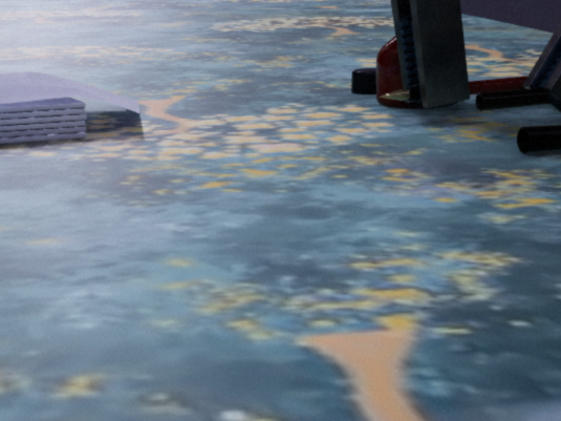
How much distance lies between pixel (284, 373) and the black cylinder seen at (536, 96), point to point (centimetres)? Return JSON. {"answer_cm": 39.1}
Ranking pixel (154, 351) and the black cylinder seen at (536, 96) by distance from the camera, which comes out farther? Return JSON. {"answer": "black cylinder seen at (536, 96)"}
Pixel (6, 338): less than 90 cm from camera? Return JSON. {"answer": true}
From the camera, how far is pixel (284, 373) (centimetres)? Return JSON. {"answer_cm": 35.0}
How far away does pixel (503, 301) sit from the point where this was shot (centimetres)? Return JSON. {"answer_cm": 41.1}
Taking 200 cm as the threshold, is pixel (403, 47) beyond it from the camera? Return JSON. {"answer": false}
How far off is pixel (366, 64) from pixel (547, 95) (centimetres)? Return JSON. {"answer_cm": 35.7}
closer to camera: pixel (547, 95) or pixel (366, 64)? Return JSON. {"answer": "pixel (547, 95)"}
